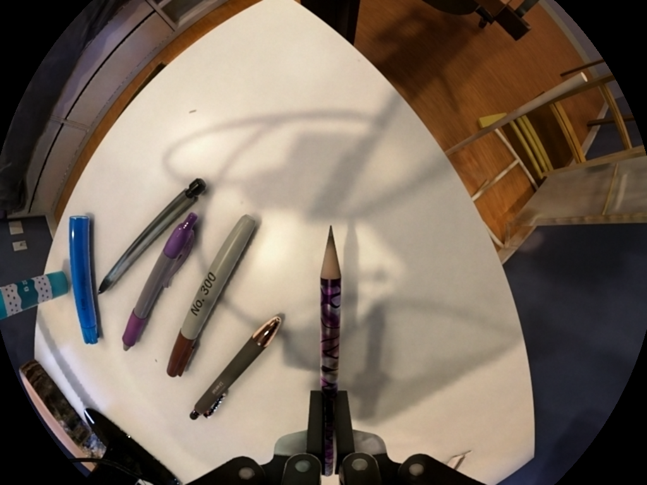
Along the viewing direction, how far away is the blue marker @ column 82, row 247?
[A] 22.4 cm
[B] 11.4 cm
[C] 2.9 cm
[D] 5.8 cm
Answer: [B] 11.4 cm
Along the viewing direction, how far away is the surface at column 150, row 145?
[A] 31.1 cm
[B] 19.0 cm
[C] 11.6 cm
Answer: [C] 11.6 cm
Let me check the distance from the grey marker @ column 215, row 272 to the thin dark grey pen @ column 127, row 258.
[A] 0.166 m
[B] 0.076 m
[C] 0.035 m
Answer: [B] 0.076 m
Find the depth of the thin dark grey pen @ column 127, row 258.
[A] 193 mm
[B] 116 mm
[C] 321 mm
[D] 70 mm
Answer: [B] 116 mm
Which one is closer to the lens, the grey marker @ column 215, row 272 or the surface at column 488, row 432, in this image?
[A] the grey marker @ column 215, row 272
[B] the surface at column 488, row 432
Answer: [A] the grey marker @ column 215, row 272
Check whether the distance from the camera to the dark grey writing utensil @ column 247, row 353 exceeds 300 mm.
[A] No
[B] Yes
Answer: [A] No
